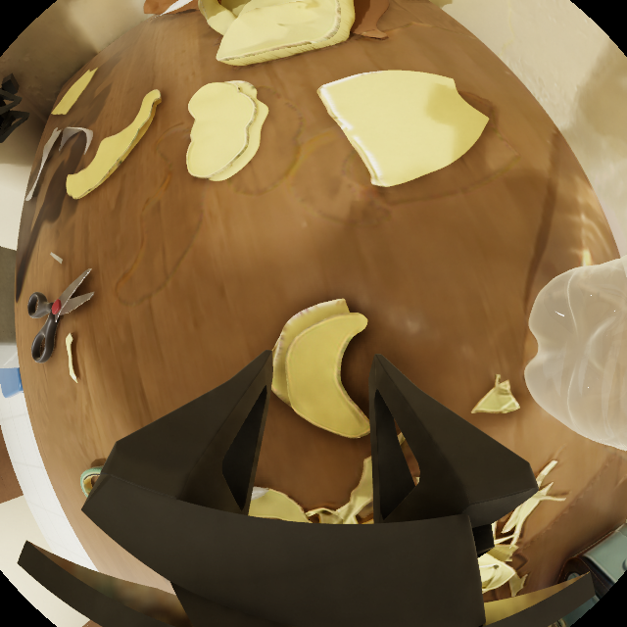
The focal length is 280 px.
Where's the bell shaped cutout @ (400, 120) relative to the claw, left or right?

Pretty sure it's right.

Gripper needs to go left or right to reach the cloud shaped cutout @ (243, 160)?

Hmm, left.

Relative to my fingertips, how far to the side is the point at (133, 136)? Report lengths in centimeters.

16.6 centimeters left, roughly.

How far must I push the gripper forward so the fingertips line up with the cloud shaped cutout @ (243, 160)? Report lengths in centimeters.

Something like 9.3 centimeters.

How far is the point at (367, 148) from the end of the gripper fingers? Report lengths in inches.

4.9 inches in a straight line.

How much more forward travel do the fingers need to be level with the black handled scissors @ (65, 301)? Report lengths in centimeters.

I'd say 5.2 centimeters.

